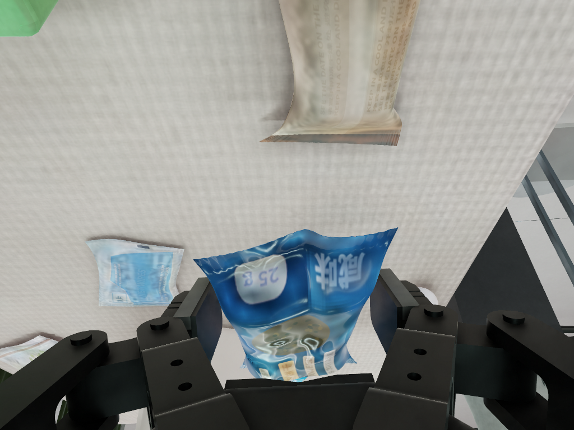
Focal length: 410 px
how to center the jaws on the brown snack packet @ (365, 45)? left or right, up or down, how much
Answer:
Right: 3.1cm, up: 9.9cm.
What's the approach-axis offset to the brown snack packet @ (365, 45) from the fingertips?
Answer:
About 4.9cm.
